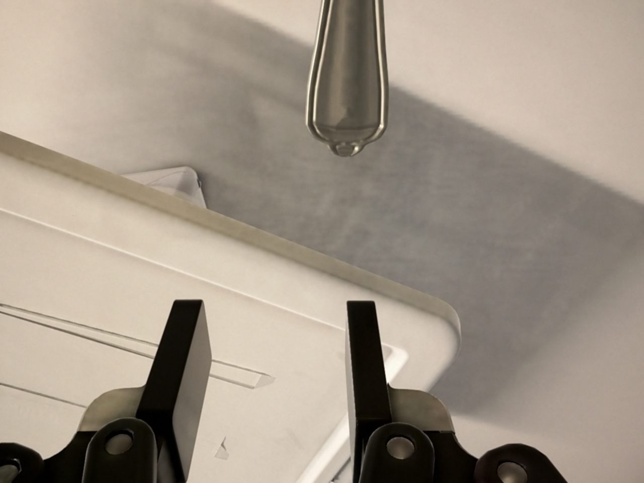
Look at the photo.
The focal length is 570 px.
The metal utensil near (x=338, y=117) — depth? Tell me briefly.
Approximately 6.9 in.

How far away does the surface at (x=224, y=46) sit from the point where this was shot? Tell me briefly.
About 12.1 in.

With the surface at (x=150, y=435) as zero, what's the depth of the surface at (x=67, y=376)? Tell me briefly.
by 6.6 in

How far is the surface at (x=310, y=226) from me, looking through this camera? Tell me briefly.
Close to 14.6 in.

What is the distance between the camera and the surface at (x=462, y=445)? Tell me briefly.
19.6 in from the camera.

